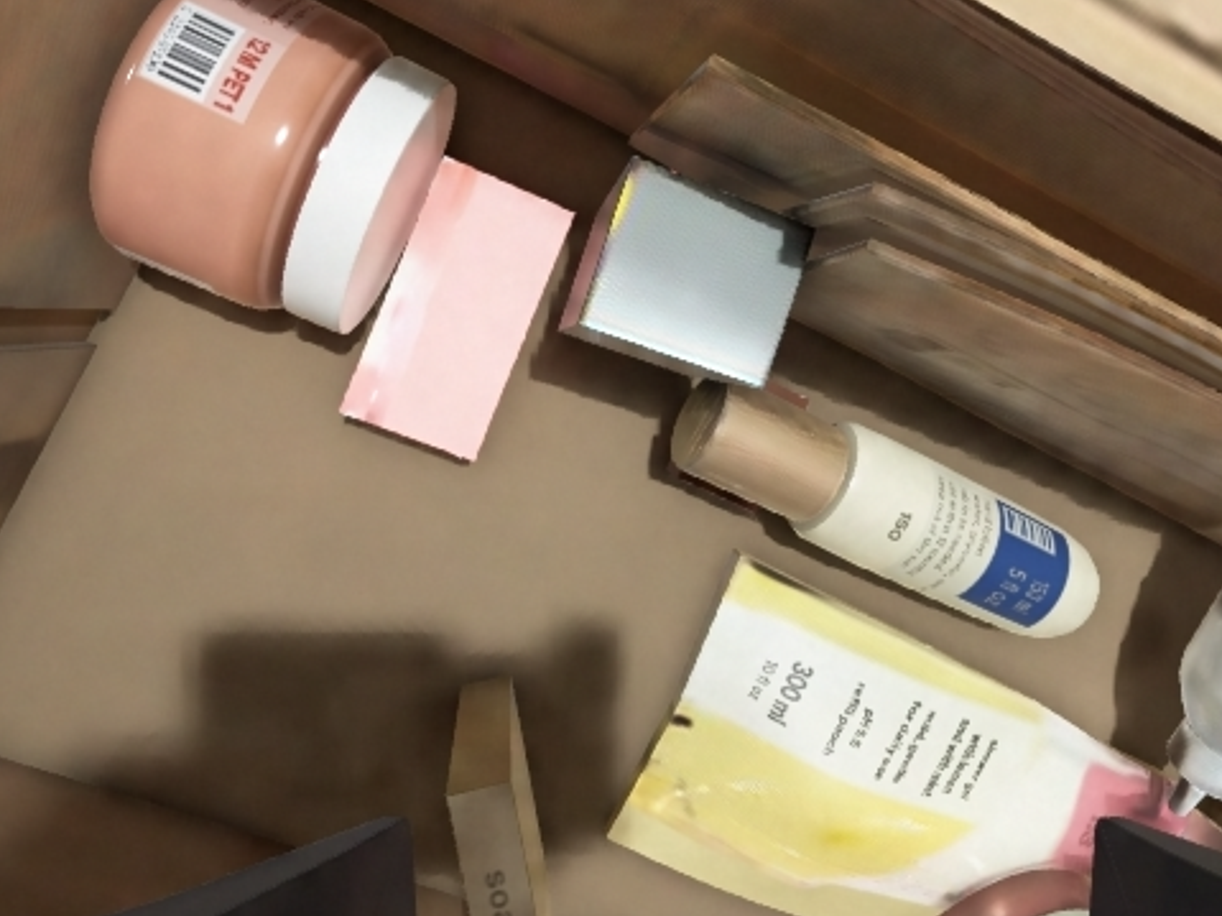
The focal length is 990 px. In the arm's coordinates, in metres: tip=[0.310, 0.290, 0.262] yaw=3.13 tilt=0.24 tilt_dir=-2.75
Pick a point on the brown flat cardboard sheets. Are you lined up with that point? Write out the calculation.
Brown flat cardboard sheets: pixel (1016, 348)
Where the gripper would land: (581, 497)
Gap right in the picture ≈ 0.112 m
Gap up in the picture ≈ 0.055 m
Picture right, in the arm's axes = (cos(yaw), sin(yaw)) = (cos(3.13), sin(3.13)) = (-1.000, 0.012)
Picture up, in the arm's axes = (-sin(yaw), cos(yaw)) = (-0.012, -1.000)
Move = gap right × picture right + gap up × picture up = 0.112 × (-1.000, 0.012) + 0.055 × (-0.012, -1.000) = (-0.113, -0.054) m
New position = tip + move = (0.310, 0.290) + (-0.113, -0.054) = (0.197, 0.236) m
Length of the move = √((-0.113)² + (-0.054)²) = 0.125 m
Lined up (within 0.02 m)? 0.125 ≥ 0.02, so no
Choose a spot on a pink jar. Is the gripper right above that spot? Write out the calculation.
Pink jar: pixel (172, 118)
Where the gripper would land: (581, 497)
Gap right in the picture ≈ -0.106 m
Gap up in the picture ≈ 0.114 m
Picture right, in the arm's axes = (cos(yaw), sin(yaw)) = (cos(3.13), sin(3.13)) = (-1.000, 0.012)
Picture up, in the arm's axes = (-sin(yaw), cos(yaw)) = (-0.012, -1.000)
Move = gap right × picture right + gap up × picture up = -0.106 × (-1.000, 0.012) + 0.114 × (-0.012, -1.000) = (0.105, -0.115) m
New position = tip + move = (0.310, 0.290) + (0.105, -0.115) = (0.415, 0.175) m
Length of the move = √(0.105² + (-0.115)²) = 0.156 m
Lined up (within 0.02 m)? 0.156 ≥ 0.02, so no
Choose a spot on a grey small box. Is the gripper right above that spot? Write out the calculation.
Grey small box: pixel (741, 261)
Where the gripper would land: (581, 497)
Gap right in the picture ≈ 0.036 m
Gap up in the picture ≈ 0.078 m
Picture right, in the arm's axes = (cos(yaw), sin(yaw)) = (cos(3.13), sin(3.13)) = (-1.000, 0.012)
Picture up, in the arm's axes = (-sin(yaw), cos(yaw)) = (-0.012, -1.000)
Move = gap right × picture right + gap up × picture up = 0.036 × (-1.000, 0.012) + 0.078 × (-0.012, -1.000) = (-0.037, -0.078) m
New position = tip + move = (0.310, 0.290) + (-0.037, -0.078) = (0.273, 0.212) m
Length of the move = √((-0.037)² + (-0.078)²) = 0.086 m
Lined up (within 0.02 m)? 0.086 ≥ 0.02, so no
